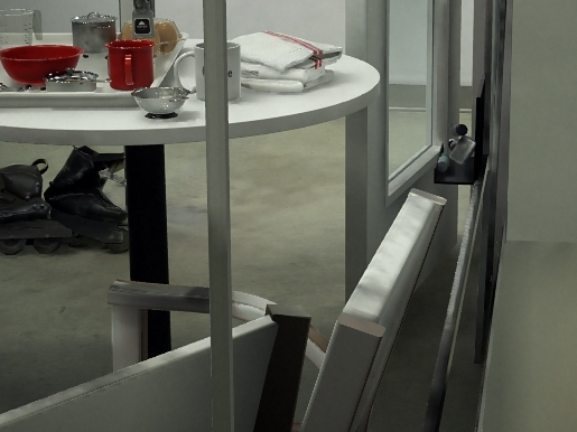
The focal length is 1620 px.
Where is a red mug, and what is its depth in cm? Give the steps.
Pixel: (137, 60)
Endpoints: (108, 66), (153, 63)
Size in pixels = √((153 − 108)² + (66 − 63)²) = 45 px
True size ≈ 8.1 cm
Distance from the camera = focal length × true size ÷ size in pixels = 1620 × 8.1 ÷ 45 = 291.6 cm
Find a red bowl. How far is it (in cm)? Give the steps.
Pixel: (35, 66)
Endpoints: (2, 64), (77, 64)
Size in pixels = 77 − 2 = 75 px
True size ≈ 13.6 cm
Distance from the camera = focal length × true size ÷ size in pixels = 1620 × 13.6 ÷ 75 = 293.8 cm
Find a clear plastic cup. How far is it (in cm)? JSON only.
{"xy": [11, 35], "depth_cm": 327.9}
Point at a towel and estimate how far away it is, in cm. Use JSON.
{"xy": [284, 56], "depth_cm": 295.4}
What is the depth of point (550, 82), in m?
4.43
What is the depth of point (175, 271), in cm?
427.7
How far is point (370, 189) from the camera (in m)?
3.62
